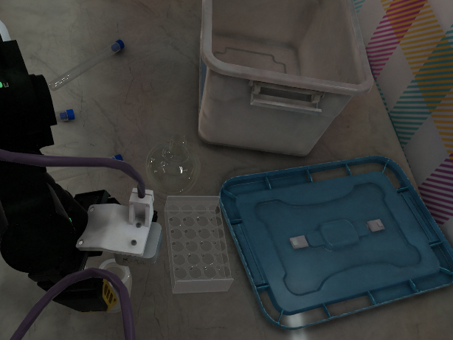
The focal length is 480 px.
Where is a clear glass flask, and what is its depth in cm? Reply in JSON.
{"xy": [173, 168], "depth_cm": 66.0}
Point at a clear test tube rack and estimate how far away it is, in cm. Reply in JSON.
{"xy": [201, 276], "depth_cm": 61.9}
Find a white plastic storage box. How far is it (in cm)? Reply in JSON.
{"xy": [305, 21], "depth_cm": 88.6}
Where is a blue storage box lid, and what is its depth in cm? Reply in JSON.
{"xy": [357, 231], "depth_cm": 73.7}
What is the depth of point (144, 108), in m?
0.782
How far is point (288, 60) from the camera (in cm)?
91.3
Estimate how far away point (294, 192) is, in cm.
74.9
